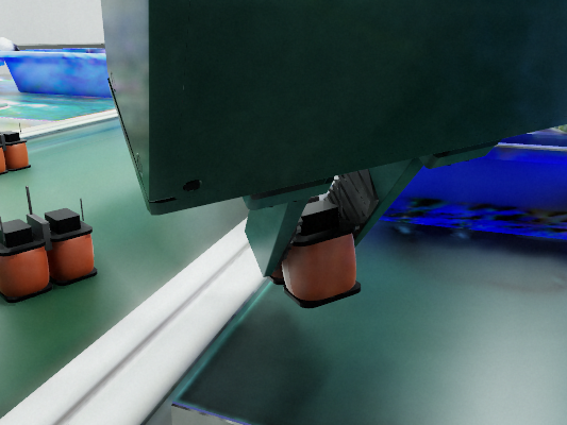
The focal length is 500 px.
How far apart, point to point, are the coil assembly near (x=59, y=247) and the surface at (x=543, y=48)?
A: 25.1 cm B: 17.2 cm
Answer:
A: 25.1 cm
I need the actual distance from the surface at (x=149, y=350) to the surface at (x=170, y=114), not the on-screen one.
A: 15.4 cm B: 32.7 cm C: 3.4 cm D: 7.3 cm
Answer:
A: 15.4 cm
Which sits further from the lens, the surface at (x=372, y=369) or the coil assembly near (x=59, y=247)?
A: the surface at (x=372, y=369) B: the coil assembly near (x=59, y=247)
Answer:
B: the coil assembly near (x=59, y=247)
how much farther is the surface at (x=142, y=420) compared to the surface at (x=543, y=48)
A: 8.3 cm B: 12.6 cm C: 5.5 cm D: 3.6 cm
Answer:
C: 5.5 cm
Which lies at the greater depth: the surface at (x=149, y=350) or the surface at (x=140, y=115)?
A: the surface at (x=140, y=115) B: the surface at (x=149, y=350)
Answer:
B: the surface at (x=149, y=350)
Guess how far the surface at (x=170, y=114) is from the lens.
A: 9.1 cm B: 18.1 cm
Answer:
A: 9.1 cm
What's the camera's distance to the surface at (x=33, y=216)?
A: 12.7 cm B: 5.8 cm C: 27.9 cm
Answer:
C: 27.9 cm
